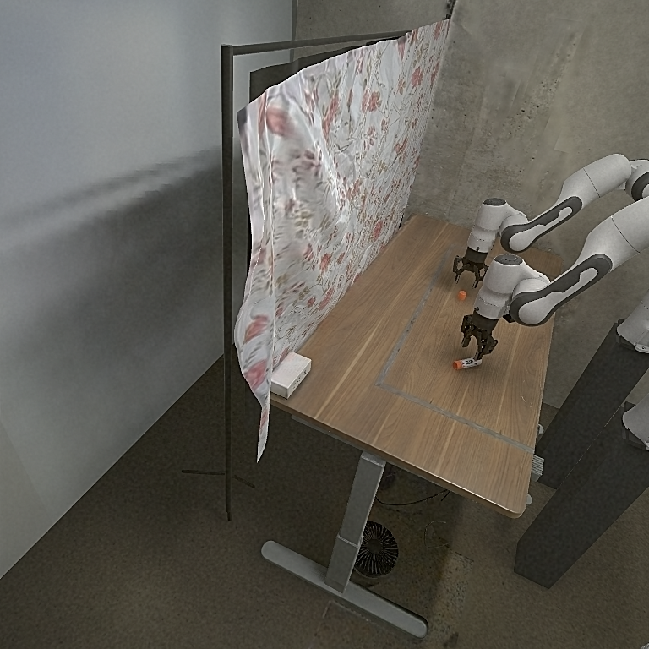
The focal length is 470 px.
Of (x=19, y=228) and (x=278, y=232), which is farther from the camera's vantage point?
(x=19, y=228)

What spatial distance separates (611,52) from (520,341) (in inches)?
45.04

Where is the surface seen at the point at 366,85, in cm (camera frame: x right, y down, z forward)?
(10.1, -57.4, 112.7)

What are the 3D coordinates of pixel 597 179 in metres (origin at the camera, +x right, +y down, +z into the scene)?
(0.838, -0.444, 1.437)

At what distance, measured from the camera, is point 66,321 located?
1569 millimetres

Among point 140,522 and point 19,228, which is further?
point 140,522

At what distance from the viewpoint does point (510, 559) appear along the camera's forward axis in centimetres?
193.3

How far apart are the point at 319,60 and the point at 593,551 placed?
2.167 m

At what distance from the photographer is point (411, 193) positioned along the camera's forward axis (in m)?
2.380

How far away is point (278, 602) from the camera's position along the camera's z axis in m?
1.706

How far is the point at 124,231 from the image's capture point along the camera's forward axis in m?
1.682

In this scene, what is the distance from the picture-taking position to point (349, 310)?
1683 millimetres

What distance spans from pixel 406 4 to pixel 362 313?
1.347 meters

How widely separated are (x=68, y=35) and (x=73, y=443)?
1361 mm

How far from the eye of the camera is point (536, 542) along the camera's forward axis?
5.764 feet

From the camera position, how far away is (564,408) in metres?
2.073
